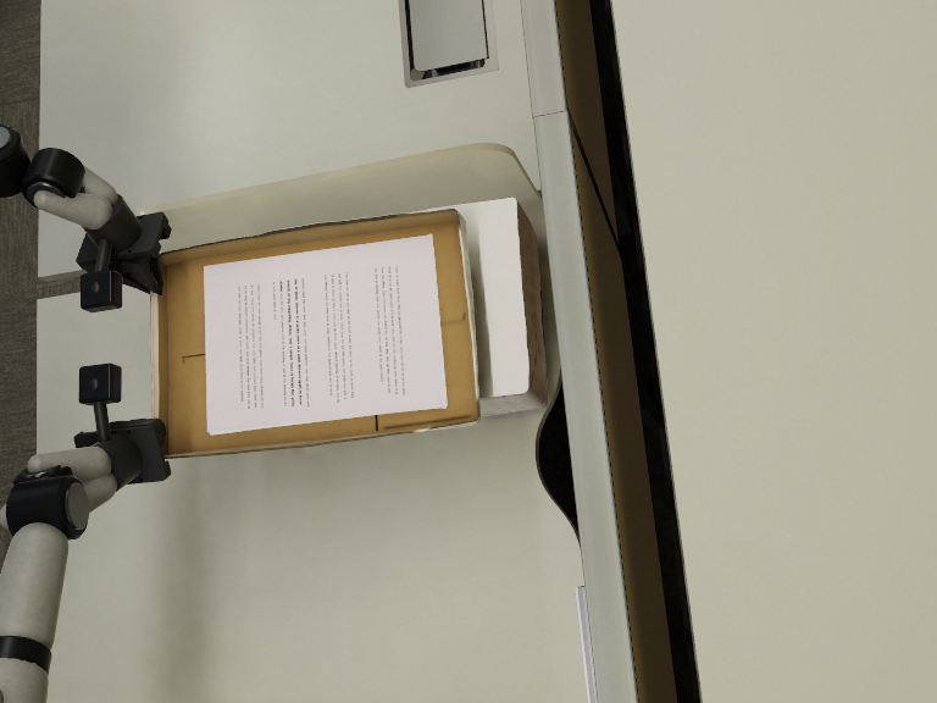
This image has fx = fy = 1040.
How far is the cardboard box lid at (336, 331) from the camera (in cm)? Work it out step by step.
Actual size ≈ 40.7 cm
Edges: (150, 354), (474, 315)
Size in pixels = √((474 − 150)² + (354 − 315)²) = 326 px
Depth = focal length × actual size / size in pixels = 1040 × 40.7 / 326 = 129.8 cm
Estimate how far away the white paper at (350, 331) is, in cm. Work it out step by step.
Actual size ≈ 29.9 cm
Edges: (205, 348), (440, 321)
Size in pixels = √((440 − 205)² + (348 − 321)²) = 237 px
Depth = focal length × actual size / size in pixels = 1040 × 29.9 / 237 = 131.2 cm
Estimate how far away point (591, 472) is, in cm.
107.7
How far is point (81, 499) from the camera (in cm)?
104.0
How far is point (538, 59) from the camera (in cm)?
118.6
